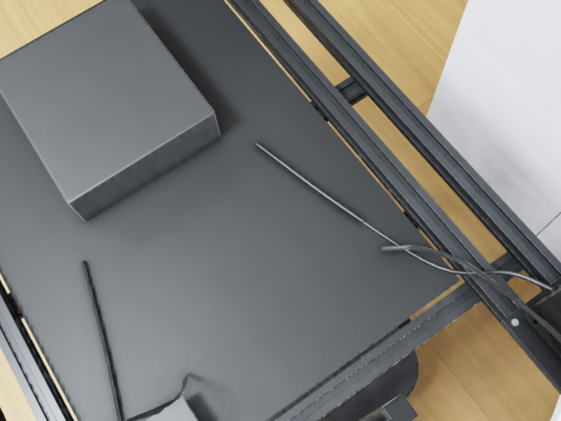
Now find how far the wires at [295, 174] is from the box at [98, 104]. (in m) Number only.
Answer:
0.290
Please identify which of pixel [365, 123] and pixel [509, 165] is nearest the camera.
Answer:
pixel [365, 123]
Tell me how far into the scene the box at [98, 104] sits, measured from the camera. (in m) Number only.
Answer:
0.841
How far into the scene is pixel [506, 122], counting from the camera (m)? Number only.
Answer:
1.324
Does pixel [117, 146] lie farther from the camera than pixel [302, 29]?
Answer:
no
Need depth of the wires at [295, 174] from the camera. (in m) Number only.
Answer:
0.861
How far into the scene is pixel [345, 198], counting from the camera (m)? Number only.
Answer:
0.851
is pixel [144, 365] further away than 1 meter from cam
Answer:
no
